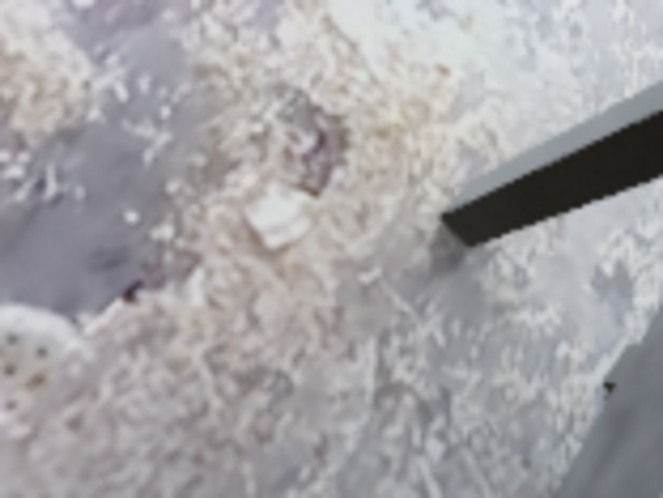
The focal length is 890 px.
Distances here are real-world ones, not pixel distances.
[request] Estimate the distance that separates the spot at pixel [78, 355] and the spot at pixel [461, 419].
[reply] My estimate is 36.8 cm.
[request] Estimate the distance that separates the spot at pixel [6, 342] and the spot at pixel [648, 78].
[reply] My estimate is 76.3 cm.
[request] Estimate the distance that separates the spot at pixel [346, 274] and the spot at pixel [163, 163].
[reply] My estimate is 20.5 cm.
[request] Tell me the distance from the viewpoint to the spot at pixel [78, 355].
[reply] 86.8 cm or so.
